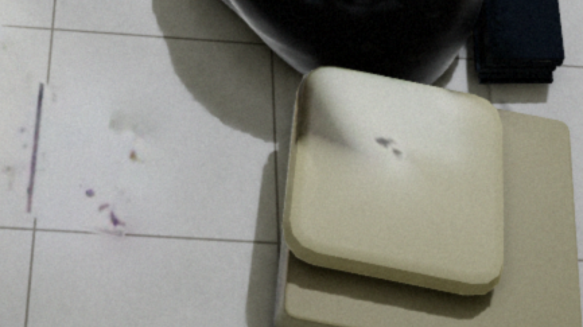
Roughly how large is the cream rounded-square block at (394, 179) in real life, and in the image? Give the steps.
True size ≈ 25.8 cm
Edge pixels: (289, 158), (503, 201)
Size in the image = sqrt((503 - 289)^2 + (201 - 158)^2) = 218 px
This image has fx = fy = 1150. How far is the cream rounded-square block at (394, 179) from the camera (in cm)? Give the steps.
Distance = focal length * true size / size in the image = 1150 * 25.8 / 218 = 136.1 cm
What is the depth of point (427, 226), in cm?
132.7
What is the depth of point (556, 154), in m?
1.453
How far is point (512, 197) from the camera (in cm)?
141.2
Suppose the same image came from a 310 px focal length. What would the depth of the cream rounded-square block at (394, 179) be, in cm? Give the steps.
Distance = focal length * true size / size in the image = 310 * 25.8 / 218 = 36.7 cm
